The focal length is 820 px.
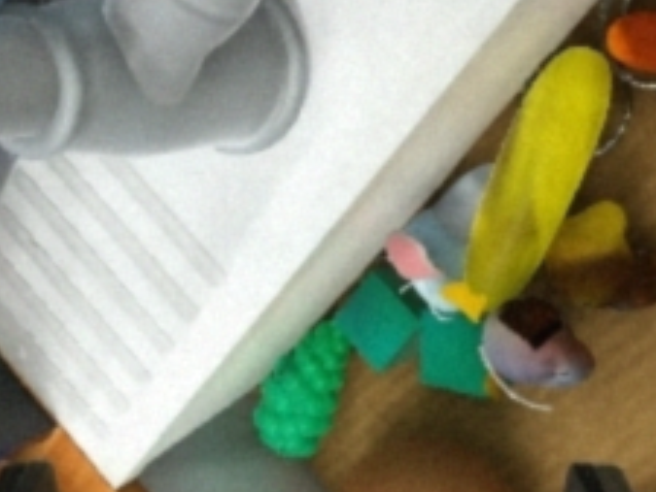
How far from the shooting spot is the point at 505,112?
299 mm

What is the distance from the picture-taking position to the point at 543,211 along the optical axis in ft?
0.862

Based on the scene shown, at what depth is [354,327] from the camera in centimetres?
32.5

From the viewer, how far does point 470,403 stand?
1.087 feet

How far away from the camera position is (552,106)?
257mm

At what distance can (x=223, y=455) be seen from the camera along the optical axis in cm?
35.5

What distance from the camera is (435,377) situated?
0.306 meters

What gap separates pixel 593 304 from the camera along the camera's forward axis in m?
0.269

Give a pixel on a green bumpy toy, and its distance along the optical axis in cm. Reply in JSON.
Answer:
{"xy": [293, 394], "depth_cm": 34.6}
